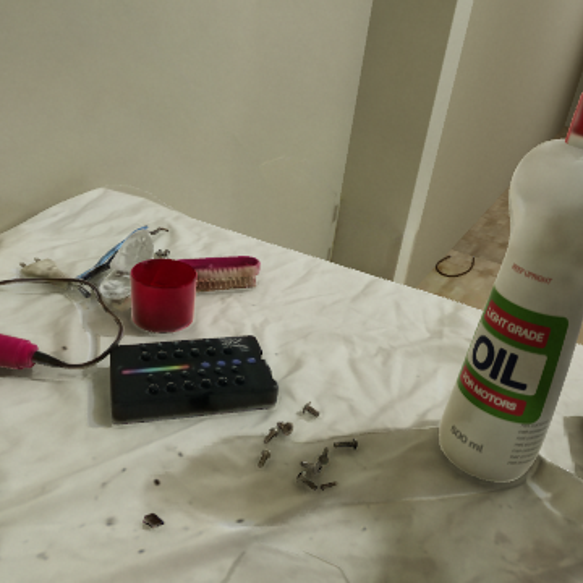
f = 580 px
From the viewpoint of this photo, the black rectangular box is 42 centimetres away.
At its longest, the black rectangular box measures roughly 12 centimetres.
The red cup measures 5 centimetres across.
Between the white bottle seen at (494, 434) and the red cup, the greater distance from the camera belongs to the red cup.
